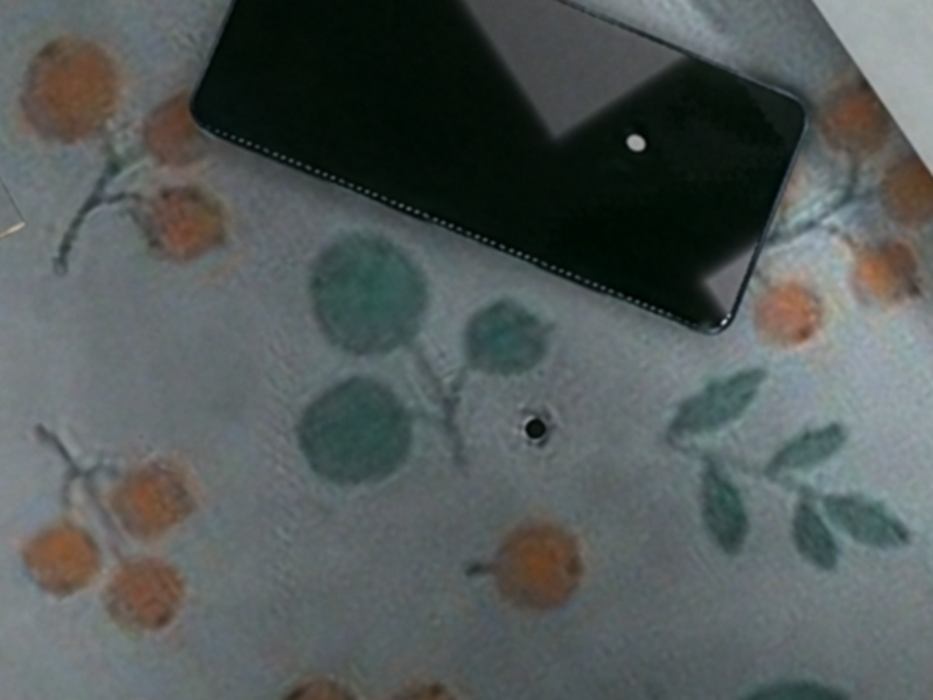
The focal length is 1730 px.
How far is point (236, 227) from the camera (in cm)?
47.7
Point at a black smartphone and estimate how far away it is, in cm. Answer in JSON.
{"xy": [578, 154], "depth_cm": 48.0}
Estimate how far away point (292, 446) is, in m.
0.475
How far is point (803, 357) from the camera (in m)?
0.491
